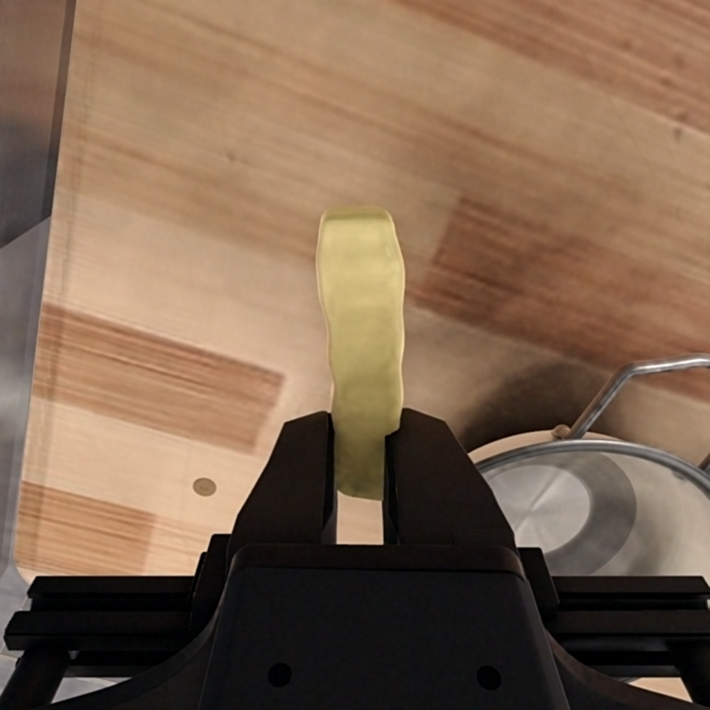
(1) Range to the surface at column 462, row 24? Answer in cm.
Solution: 13.1 cm
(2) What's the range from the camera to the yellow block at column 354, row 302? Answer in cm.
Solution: 10.3 cm
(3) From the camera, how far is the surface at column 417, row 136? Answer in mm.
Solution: 141 mm
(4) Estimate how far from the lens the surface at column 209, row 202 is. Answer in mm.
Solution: 148 mm
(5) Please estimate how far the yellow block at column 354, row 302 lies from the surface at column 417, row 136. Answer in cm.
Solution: 5.7 cm
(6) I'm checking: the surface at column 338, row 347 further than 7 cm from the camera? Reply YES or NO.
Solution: YES
